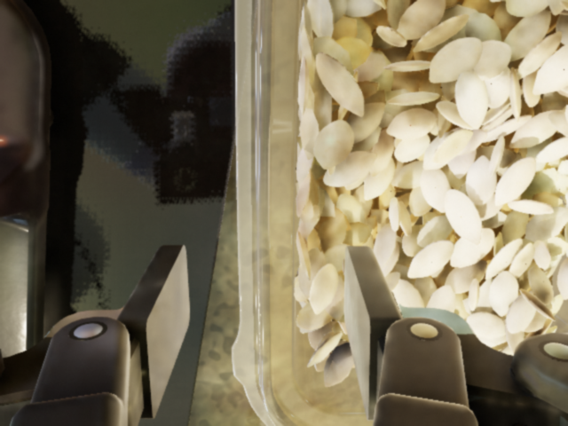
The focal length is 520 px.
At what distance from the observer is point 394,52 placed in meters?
0.17

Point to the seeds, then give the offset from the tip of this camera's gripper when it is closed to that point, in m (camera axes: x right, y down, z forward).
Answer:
(324, 157), offset (0.017, -0.033, 0.025)

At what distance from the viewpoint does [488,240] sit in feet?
0.58

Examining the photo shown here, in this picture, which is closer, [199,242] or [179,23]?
[179,23]

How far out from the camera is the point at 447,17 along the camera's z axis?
0.520 ft

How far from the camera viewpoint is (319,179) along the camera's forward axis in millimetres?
179

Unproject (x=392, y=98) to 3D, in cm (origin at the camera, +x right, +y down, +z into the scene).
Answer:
(3.5, -3.7, 16.8)

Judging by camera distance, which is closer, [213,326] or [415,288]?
[415,288]

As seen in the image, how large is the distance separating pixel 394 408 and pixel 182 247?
7.4cm

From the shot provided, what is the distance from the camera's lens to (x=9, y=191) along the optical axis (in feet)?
0.50

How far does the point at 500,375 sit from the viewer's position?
0.262 ft

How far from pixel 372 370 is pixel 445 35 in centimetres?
10.6

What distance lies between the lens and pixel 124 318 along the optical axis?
0.09 m

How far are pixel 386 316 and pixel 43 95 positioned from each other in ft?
0.43

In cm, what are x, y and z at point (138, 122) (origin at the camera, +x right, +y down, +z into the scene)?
(-5.5, -3.4, 19.3)

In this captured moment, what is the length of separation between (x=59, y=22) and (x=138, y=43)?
0.03 meters

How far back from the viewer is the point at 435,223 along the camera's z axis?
18.5cm

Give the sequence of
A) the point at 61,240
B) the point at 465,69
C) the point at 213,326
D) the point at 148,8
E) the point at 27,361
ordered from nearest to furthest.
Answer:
1. the point at 27,361
2. the point at 465,69
3. the point at 148,8
4. the point at 61,240
5. the point at 213,326
